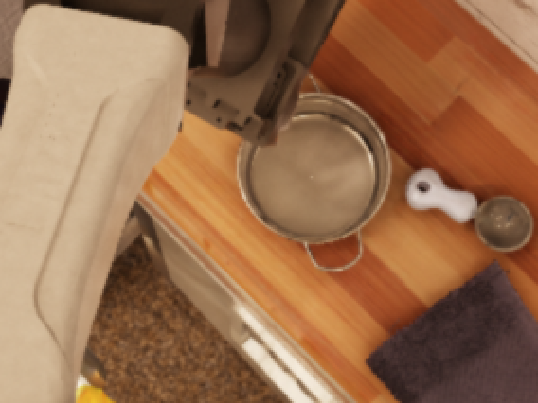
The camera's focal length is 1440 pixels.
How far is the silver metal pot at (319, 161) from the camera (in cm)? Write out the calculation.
Physical span ≈ 9.5 cm
Edges: (273, 232), (369, 113)
Apparent span = √((369 − 273)² + (232 − 113)²) = 153 px
Distance = focal length × physical span ÷ apparent span = 1440 × 9.5 ÷ 153 = 89.4 cm
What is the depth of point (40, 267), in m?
0.463
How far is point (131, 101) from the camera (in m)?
0.526
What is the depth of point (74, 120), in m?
0.512
